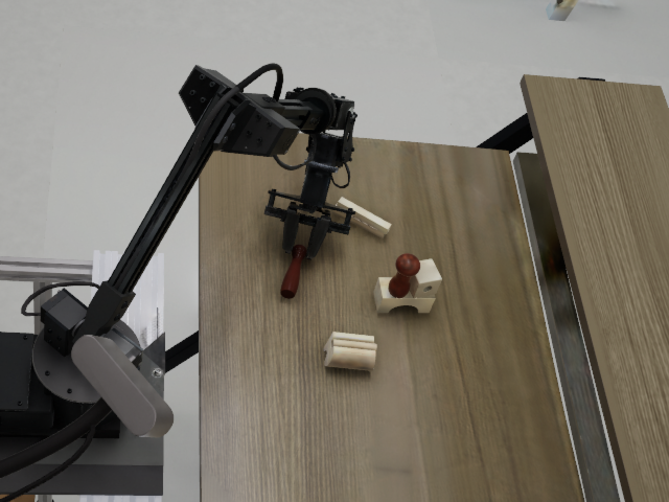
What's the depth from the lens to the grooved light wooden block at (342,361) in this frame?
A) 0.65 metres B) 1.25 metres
B
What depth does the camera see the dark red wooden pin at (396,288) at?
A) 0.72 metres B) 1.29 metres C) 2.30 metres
B
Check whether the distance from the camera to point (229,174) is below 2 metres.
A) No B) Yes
B
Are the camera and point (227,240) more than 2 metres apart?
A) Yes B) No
B
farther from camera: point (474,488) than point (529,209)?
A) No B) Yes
A
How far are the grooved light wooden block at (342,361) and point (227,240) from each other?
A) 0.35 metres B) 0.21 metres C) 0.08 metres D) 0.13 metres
B
